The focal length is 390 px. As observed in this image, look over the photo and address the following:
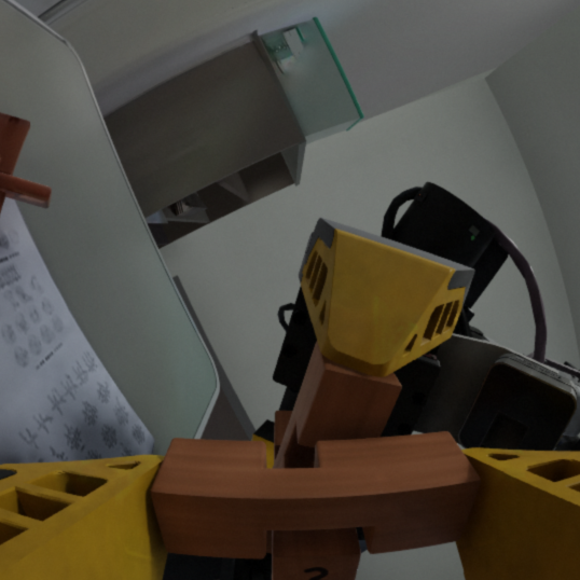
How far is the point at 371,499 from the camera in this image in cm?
6.1

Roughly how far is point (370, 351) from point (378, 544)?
0.04m

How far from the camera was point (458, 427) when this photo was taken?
16.9 centimetres

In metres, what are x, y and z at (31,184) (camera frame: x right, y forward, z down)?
(-0.153, 0.189, -0.062)

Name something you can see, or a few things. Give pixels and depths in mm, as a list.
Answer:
- translucent green box (323,112): 880 mm

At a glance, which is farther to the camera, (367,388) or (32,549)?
(367,388)

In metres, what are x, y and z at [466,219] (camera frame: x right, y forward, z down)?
(0.102, 0.206, -0.041)

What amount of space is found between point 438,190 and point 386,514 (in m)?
0.20

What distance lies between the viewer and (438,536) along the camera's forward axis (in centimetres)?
6.4

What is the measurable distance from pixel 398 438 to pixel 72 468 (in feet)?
0.22

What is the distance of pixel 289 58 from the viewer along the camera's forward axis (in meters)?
0.84

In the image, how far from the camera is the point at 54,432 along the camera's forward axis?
20.5 centimetres

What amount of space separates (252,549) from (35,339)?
0.23 meters

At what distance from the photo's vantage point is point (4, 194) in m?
0.19

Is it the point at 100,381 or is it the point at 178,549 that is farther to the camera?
the point at 100,381

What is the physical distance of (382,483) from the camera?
0.208ft

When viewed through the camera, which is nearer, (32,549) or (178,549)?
(32,549)

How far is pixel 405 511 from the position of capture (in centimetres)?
6.2
